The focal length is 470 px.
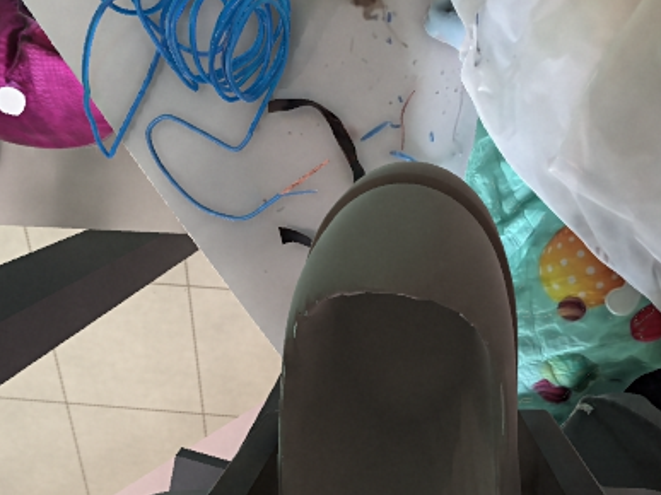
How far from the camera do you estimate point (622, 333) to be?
0.26 m

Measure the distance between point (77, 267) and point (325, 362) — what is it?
3.113 feet

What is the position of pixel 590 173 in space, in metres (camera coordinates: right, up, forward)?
(0.135, 0.037, 0.221)

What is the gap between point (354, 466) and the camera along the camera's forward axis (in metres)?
0.09

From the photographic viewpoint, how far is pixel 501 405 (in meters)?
0.07

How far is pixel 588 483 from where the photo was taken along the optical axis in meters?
0.06

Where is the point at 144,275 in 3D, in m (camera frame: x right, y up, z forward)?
(-0.383, -0.069, 1.125)

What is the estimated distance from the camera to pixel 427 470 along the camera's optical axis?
0.09 metres

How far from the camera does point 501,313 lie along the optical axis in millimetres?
70

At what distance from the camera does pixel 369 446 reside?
0.316 ft

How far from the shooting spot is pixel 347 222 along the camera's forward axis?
7.3 centimetres

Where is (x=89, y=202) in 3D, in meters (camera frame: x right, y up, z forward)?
(-0.410, 0.075, 0.946)

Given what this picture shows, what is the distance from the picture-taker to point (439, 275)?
59mm
